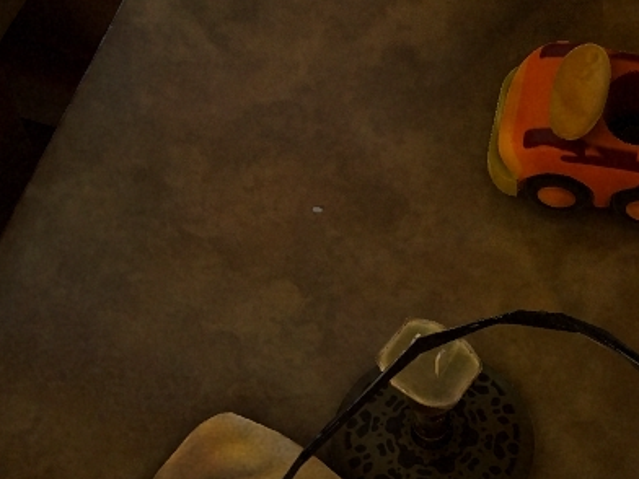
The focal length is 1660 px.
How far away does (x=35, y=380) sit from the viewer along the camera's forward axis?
818 mm

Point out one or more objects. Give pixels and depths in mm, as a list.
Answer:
- orange toy car [592, 139]: 798 mm

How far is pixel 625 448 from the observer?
0.778 metres

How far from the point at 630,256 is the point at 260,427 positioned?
203mm

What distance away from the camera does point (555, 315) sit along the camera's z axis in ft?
1.773

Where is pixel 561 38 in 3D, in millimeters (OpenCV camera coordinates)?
(130, -108, 892)

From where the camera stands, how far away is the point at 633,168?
31.22 inches

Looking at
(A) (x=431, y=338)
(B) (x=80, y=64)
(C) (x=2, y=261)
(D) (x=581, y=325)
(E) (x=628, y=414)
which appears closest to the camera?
(A) (x=431, y=338)

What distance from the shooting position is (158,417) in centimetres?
80.3

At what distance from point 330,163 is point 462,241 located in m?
0.083

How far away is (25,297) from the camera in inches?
33.11

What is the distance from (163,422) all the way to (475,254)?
0.576 ft

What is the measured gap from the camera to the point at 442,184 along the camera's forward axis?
854 mm

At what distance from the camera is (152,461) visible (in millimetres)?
793

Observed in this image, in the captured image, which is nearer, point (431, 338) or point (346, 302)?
point (431, 338)

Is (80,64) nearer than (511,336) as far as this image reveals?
No

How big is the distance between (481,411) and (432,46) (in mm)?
220

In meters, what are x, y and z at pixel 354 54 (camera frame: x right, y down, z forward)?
(0.019, -0.100, 0.897)
